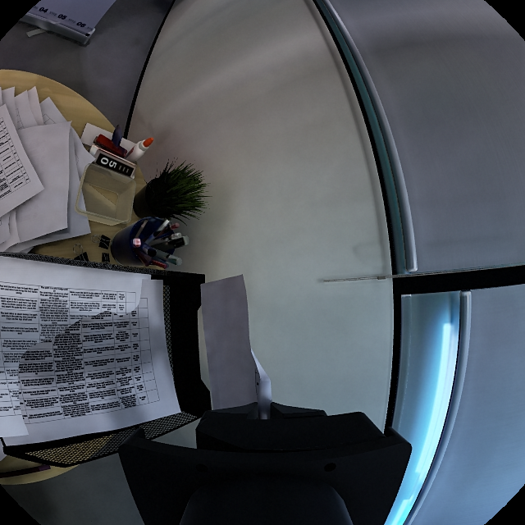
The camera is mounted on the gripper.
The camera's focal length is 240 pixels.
which way to nudge the arm for the green potted plant, left or right
=> left
To have my jaws aim straight at the green potted plant, which way in my camera view: up or down?
=> up
Distance the end effector must still advance to come level with the green potted plant?
=> 21.9 cm
